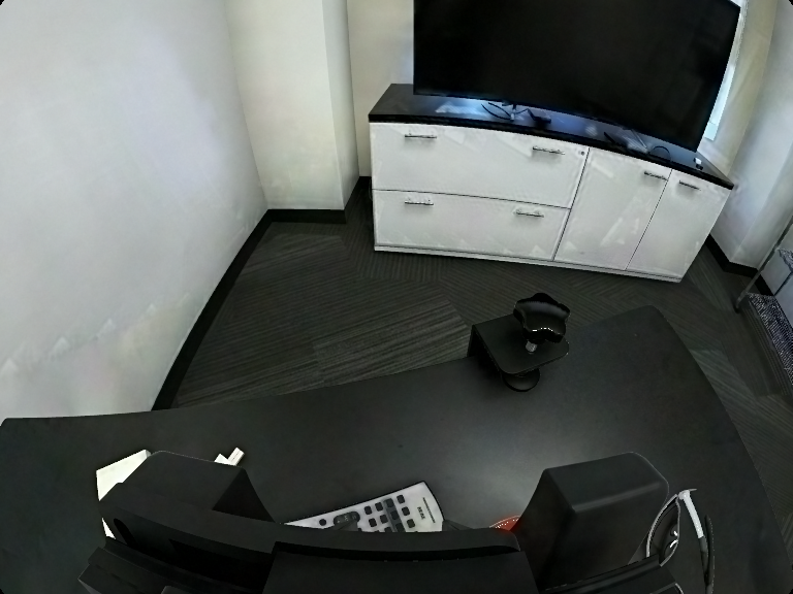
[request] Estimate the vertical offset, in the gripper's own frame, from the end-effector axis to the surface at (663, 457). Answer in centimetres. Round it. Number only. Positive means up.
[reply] -8
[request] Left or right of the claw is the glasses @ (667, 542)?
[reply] right
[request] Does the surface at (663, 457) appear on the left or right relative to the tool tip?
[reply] right
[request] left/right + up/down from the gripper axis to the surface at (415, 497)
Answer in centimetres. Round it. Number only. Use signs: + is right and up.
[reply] [1, -6]
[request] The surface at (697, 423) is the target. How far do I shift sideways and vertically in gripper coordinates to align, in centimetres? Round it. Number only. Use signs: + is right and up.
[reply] [33, -6]
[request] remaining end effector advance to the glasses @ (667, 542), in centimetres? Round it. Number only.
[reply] 3
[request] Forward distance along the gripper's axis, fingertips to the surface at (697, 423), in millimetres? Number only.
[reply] 119
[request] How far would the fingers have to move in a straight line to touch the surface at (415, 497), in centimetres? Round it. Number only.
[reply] 11
